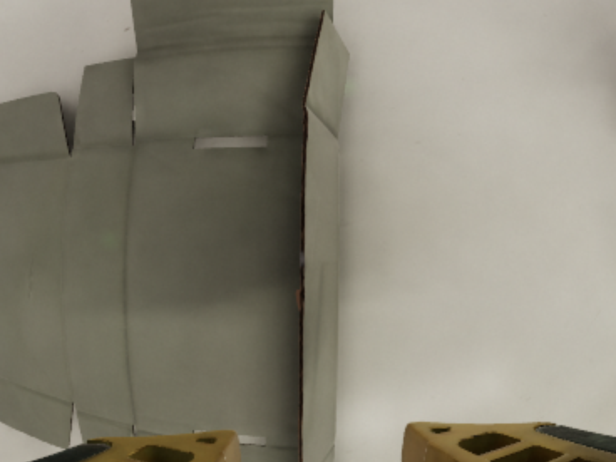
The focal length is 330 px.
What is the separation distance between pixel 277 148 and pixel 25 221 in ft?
0.47

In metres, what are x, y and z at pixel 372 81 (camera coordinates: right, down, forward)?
(0.033, -0.075, 0.150)

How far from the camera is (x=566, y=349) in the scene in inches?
5.48

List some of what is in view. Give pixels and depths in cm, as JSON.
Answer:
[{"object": "grey cardboard box", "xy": [57, 285], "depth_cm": 13.2}]

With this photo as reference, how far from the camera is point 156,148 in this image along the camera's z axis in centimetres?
14.2

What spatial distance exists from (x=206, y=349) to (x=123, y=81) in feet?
0.45

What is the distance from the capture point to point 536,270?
143mm

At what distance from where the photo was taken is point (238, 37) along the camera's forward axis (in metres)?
0.13

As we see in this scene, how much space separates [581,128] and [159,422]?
0.974 ft

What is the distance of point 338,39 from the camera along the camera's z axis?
0.13 meters

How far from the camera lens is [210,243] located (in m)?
0.14

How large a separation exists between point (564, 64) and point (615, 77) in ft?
0.23

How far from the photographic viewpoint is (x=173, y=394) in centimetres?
13.1

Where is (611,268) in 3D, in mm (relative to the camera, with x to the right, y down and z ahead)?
(194, 26, 144)

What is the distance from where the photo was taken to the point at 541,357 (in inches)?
5.45
